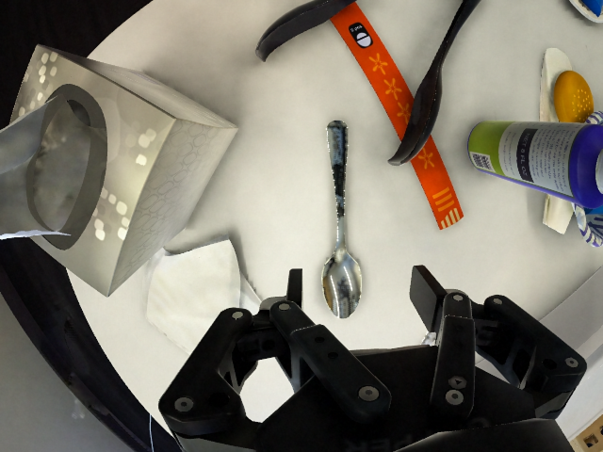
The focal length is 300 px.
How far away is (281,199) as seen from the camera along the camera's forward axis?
0.26 meters

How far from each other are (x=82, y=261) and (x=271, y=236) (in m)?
0.17

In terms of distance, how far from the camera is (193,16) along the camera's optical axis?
0.21m

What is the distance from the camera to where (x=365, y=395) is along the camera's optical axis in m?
0.07

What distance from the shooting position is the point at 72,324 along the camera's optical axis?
4.110ft

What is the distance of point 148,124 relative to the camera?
118 mm

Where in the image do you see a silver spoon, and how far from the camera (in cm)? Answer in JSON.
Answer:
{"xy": [344, 288], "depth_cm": 28.0}

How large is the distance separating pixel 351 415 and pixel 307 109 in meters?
0.23

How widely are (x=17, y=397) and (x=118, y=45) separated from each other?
1880 mm

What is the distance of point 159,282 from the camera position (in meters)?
0.28

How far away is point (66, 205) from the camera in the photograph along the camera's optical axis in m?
0.15

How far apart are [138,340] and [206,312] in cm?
12.3

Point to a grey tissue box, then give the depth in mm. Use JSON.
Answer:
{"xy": [66, 146], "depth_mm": 140}

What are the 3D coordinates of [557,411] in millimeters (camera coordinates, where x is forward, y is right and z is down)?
(66, 91, 66)

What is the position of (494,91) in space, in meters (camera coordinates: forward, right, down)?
(0.225, 0.181, -0.126)

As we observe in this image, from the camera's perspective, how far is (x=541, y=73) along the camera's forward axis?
0.21m

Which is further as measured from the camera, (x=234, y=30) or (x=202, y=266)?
(x=202, y=266)

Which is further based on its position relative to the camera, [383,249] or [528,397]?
[383,249]
